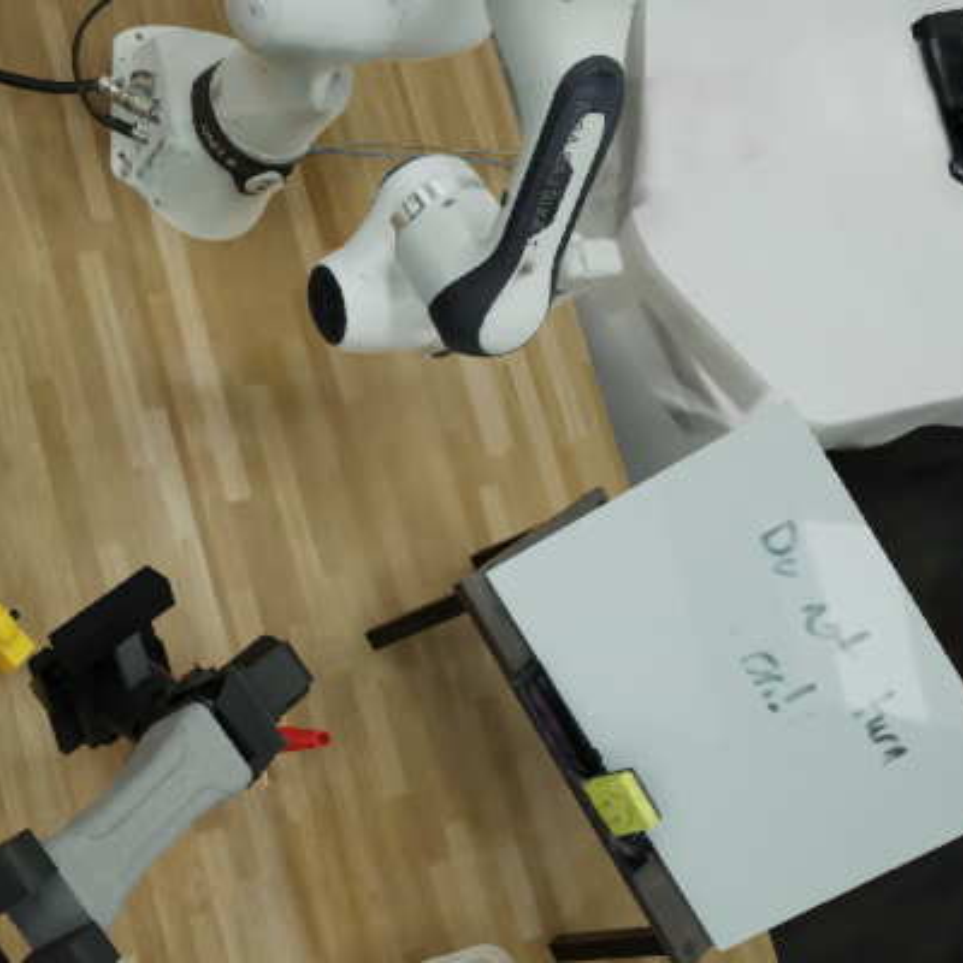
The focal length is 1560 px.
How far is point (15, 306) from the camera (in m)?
1.44
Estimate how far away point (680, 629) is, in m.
1.34
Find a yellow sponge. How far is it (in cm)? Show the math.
Position in the image: (627, 810)
Endpoints: (604, 772), (641, 830)
Span in the image = sqrt((641 - 604)^2 + (830 - 772)^2) = 69 px
Physical span ≈ 5.7 cm
Distance from the camera = focal length * physical span / span in the image = 1560 * 5.7 / 69 = 128.9 cm
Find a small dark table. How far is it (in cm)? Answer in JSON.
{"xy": [665, 920], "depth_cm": 136.8}
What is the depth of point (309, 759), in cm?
145.6
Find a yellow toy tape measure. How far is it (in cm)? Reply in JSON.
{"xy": [6, 641], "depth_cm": 129.0}
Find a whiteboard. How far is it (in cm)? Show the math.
Position in the image: (800, 774)
Endpoints: (623, 493), (859, 885)
Span in the image = sqrt((859 - 623)^2 + (885 - 493)^2) = 458 px
Physical span ≈ 39.8 cm
Distance from the camera = focal length * physical span / span in the image = 1560 * 39.8 / 458 = 135.6 cm
